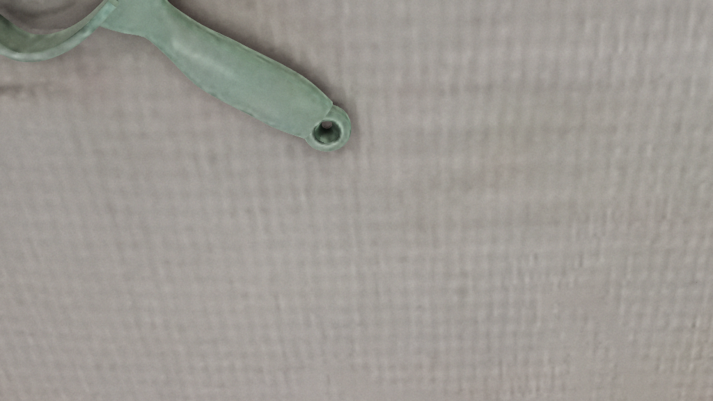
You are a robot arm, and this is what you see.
1. Looking at this photo, what's the depth of the lint roller at x=217, y=61? [meters]
about 0.366 m
2. Give the 3D distance separating the point at x=168, y=11 and the lint roller at x=217, y=61. [meters]
about 0.029 m
3. I'd like the distance from the camera to the point at x=170, y=33. [meters]
about 0.360 m
4. If you measured straight from the point at x=236, y=43 to the point at x=91, y=29 with a ruler, what would you get? [meters]
about 0.063 m
5. How far away does the point at x=91, y=29 sit from the point where this was shot? [meters]
about 0.350 m
6. camera to the point at x=135, y=11 distance pls
[meters]
about 0.355 m
